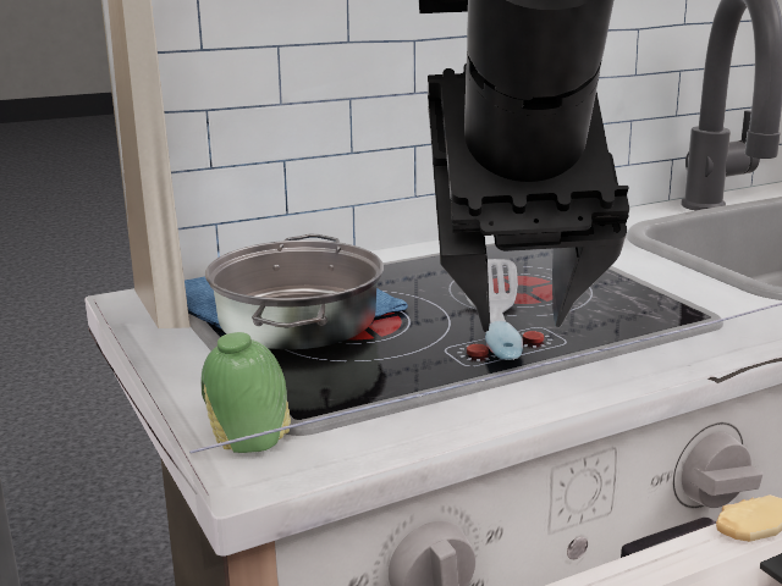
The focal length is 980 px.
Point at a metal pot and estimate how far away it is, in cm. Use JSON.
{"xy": [266, 286], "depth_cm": 59.7}
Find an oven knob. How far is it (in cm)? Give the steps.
Location: (716, 468)
Opposite edges: (684, 493), (748, 452)
Size in pixels = √((748 − 684)² + (493 − 452)²) = 76 px
True size ≈ 4.3 cm
Distance from the camera = focal length × true size / size in pixels = 980 × 4.3 / 76 = 55.4 cm
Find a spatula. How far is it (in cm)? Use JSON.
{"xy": [510, 338], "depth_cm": 52.5}
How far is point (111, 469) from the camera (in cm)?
163.5
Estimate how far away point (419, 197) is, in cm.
71.8
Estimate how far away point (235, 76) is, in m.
0.621
